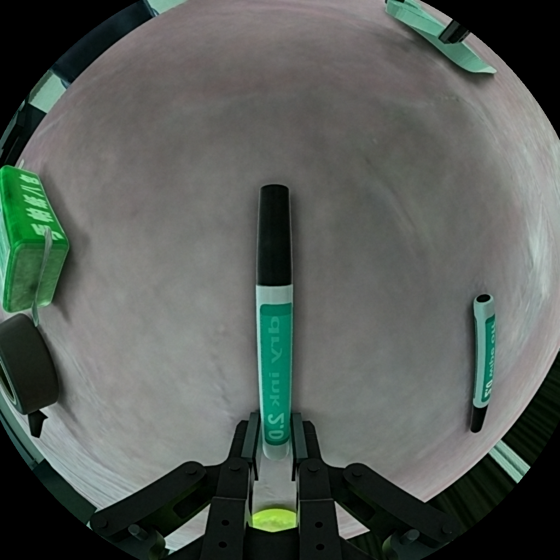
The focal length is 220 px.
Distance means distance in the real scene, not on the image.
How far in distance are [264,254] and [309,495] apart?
0.327ft

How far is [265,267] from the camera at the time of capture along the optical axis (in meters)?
0.09

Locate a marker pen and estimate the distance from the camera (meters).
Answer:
(270, 315), 0.089 meters

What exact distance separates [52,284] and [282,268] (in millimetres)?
170

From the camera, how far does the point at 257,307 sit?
0.09 meters

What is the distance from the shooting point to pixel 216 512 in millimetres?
39

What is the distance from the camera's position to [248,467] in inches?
2.59

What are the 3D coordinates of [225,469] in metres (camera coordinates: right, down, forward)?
(-0.023, 0.079, 0.063)

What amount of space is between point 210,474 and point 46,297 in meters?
0.17

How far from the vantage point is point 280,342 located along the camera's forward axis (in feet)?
0.30

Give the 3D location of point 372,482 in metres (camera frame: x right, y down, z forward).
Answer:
(0.037, 0.080, 0.052)

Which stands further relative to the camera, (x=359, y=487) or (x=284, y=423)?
(x=284, y=423)

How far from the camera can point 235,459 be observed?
0.07 m

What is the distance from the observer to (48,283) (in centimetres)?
9.1

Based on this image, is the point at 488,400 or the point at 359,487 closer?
the point at 359,487

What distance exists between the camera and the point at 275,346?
9.1cm
